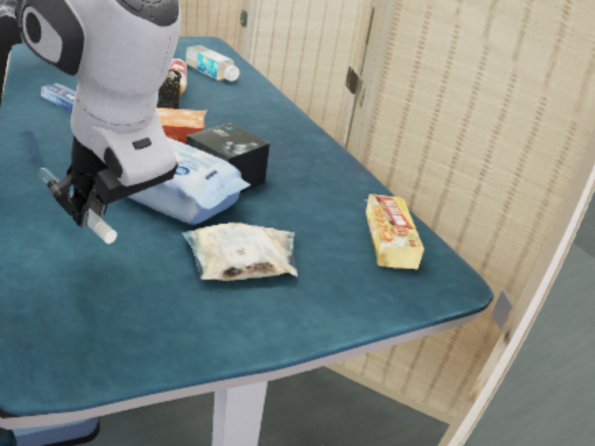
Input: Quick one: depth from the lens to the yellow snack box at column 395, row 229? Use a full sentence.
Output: The range from the camera to the yellow snack box at column 395, row 229 is 809 mm.
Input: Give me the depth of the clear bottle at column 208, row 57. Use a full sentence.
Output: The clear bottle at column 208, row 57 lies at roughly 1371 mm from the camera.
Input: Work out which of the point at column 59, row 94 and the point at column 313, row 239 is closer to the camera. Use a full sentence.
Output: Between the point at column 59, row 94 and the point at column 313, row 239, the one that comes first in depth is the point at column 313, row 239.
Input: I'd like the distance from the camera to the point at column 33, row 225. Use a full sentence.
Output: From the lens, the point at column 33, row 225 is about 746 mm away.
